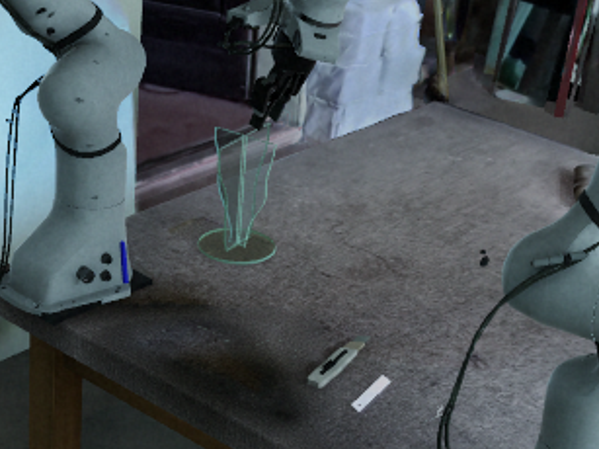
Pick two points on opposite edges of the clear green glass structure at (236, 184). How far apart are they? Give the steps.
Physical span ~ 21.5 cm
Opposite edges: (235, 263), (238, 132)
Apparent span = sqrt((238 - 235)**2 + (263 - 132)**2) = 131 px
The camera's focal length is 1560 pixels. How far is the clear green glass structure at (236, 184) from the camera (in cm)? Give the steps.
Depth = focal length * physical span / apparent span = 1560 * 21.5 / 131 = 256.0 cm
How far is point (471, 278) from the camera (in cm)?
256.4
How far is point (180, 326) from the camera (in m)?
2.36
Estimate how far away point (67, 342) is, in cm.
234.2
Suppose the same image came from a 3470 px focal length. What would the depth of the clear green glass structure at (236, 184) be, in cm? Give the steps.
Depth = focal length * physical span / apparent span = 3470 * 21.5 / 131 = 569.5 cm
